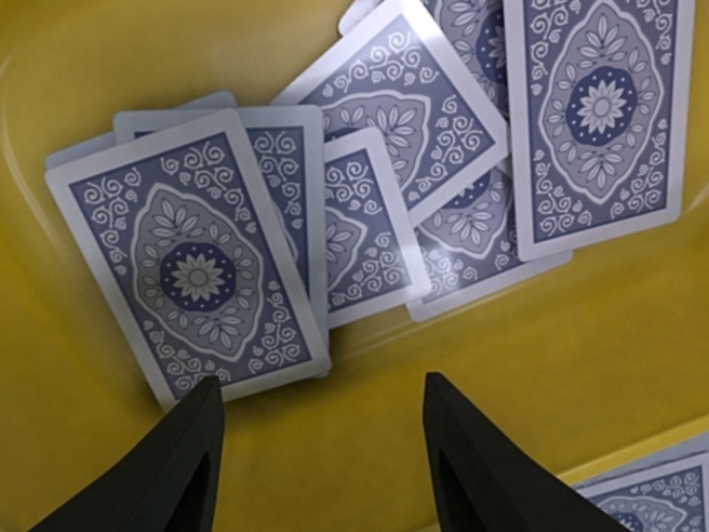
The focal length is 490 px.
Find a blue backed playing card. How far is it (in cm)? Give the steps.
Location: (366, 71)
Edge pixels: (335, 43), (464, 188)
Apparent size = √((464 - 335)² + (188 - 43)²) = 194 px
True size ≈ 5.7 cm
Distance from the camera = focal length · true size / apparent size = 490 · 5.7 / 194 = 14.4 cm
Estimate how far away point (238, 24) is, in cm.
13.6
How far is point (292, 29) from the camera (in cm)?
13.7
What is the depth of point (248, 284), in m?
0.146
